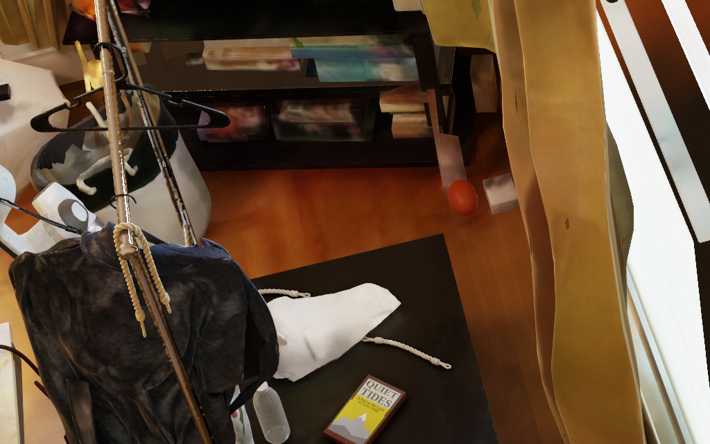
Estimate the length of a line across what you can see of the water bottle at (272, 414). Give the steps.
True size ≈ 6.1 cm
Edges: (258, 420), (284, 411)
Size in the image = sqrt((284 - 258)^2 + (420 - 411)^2) = 28 px
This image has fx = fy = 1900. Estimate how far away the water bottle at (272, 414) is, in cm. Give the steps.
Depth = focal length * true size / size in the image = 1900 * 6.1 / 28 = 413.9 cm
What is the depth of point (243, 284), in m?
3.433
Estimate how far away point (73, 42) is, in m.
5.188
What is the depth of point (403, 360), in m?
4.427
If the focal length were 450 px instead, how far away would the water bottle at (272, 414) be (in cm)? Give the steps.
Depth = focal length * true size / size in the image = 450 * 6.1 / 28 = 98.0 cm
